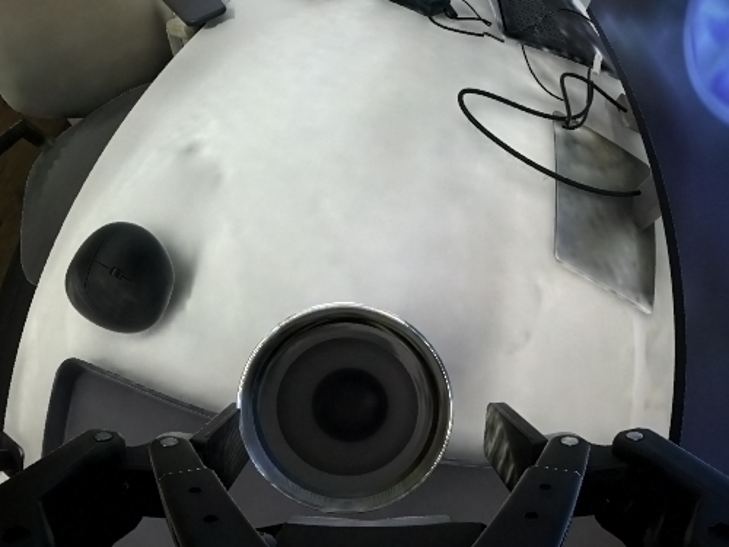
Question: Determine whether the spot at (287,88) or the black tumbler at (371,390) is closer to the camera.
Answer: The black tumbler at (371,390).

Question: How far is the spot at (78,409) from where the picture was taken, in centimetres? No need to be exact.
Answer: 22 cm.

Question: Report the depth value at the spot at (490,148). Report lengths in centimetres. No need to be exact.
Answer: 33 cm.

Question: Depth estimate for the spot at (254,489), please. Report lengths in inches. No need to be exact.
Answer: 8 in.

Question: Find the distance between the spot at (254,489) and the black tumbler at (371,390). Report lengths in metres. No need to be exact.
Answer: 0.12 m.

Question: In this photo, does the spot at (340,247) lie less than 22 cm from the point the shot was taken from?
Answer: Nope.

